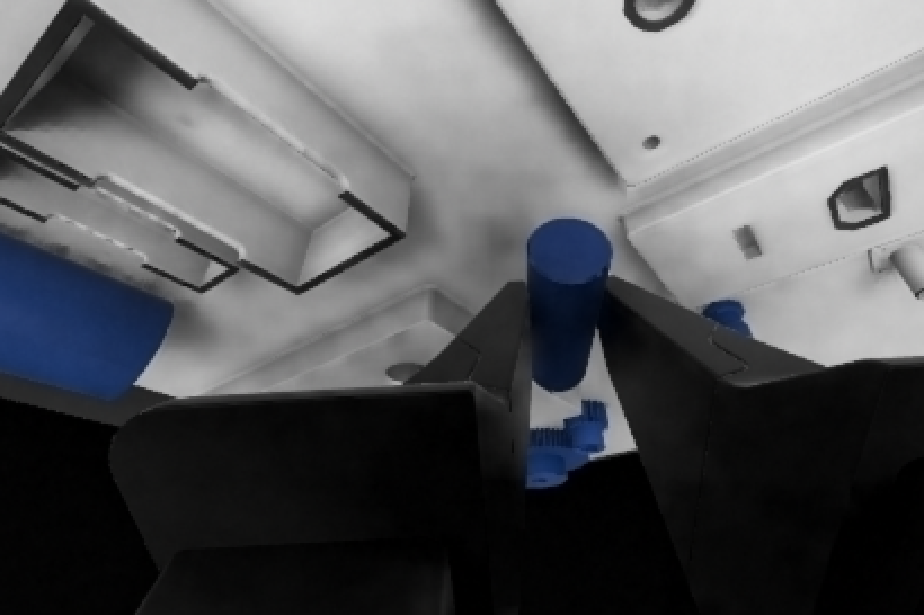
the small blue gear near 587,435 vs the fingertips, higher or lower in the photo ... lower
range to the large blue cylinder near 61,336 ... 12.7 centimetres
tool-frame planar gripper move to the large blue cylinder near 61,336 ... left: 12.8 centimetres, down: 1.6 centimetres
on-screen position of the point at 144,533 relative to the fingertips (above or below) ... below
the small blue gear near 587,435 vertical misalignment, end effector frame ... down: 11.9 centimetres
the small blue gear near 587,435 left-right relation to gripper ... right
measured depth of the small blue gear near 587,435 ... 23.4 centimetres
